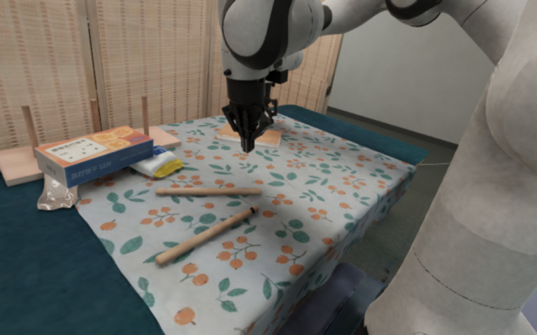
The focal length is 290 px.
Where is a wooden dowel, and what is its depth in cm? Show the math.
Pixel: (197, 190)
Edges: (155, 191), (262, 191)
Span in the image = 262 - 155 = 107 px
True span ≈ 23.5 cm
Distance = focal length × true span / span in the image = 290 × 23.5 / 107 = 63.7 cm
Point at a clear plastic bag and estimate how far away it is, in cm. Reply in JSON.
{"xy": [49, 202], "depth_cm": 53.6}
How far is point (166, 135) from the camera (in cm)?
87.8
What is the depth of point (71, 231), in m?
0.494
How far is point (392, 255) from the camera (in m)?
1.691
